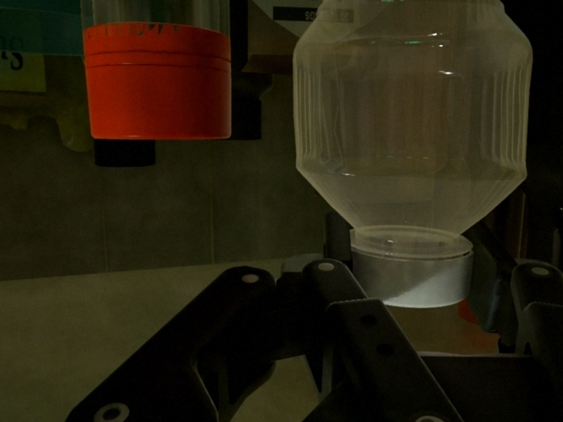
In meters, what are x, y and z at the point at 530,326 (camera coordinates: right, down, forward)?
(0.049, 0.023, 0.096)

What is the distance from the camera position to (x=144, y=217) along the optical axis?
0.395 m

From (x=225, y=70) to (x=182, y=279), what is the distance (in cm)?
28.3

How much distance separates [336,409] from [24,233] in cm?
35.1

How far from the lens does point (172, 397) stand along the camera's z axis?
0.268 feet

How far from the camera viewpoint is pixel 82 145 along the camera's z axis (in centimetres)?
33.8

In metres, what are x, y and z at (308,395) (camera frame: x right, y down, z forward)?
(0.012, 0.078, 0.210)

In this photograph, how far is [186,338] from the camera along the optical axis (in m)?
0.096

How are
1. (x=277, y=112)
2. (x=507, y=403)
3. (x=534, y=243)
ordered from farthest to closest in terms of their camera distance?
(x=277, y=112) → (x=534, y=243) → (x=507, y=403)

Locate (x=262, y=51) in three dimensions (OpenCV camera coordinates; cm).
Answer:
(-0.9, -7.4, 23.4)

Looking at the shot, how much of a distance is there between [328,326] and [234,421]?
111mm

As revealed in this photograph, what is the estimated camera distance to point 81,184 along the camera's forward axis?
0.378m

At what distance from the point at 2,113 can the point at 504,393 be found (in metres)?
0.328

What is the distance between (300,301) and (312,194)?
31.7cm

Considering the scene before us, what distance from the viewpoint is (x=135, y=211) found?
15.44 inches

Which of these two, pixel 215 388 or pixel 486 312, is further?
pixel 486 312

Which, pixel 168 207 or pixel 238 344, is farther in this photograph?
pixel 168 207

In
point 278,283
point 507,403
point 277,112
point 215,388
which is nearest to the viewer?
point 507,403

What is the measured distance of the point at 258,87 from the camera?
1.024ft

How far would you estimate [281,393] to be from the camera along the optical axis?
21.1 cm

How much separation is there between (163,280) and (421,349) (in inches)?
7.89

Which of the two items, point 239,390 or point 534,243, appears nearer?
point 239,390

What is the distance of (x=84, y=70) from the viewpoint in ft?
1.067
